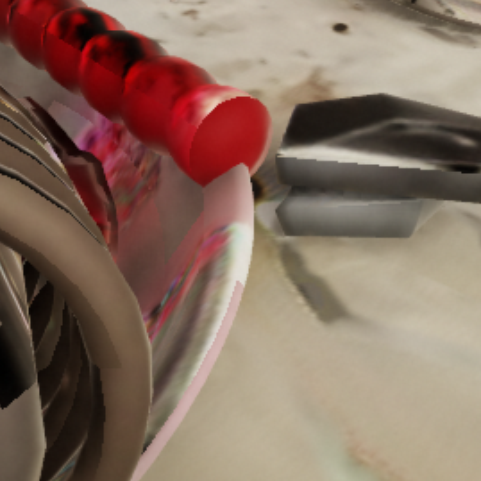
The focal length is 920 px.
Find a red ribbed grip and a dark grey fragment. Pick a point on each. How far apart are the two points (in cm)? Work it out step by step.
Red ribbed grip: pixel (106, 61), depth ≈ 17.4 cm
Dark grey fragment: pixel (358, 188), depth ≈ 18.5 cm
Gap across the image ≈ 5.4 cm
Depth gap = 18.5 − 17.4 = 1.1 cm
Distance = √(gap across the image² + depth gap²) = √(5.4² + 1.1²) = 5.5 cm
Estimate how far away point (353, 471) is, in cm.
13.9
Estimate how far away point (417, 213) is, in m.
0.191
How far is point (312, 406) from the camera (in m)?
0.151
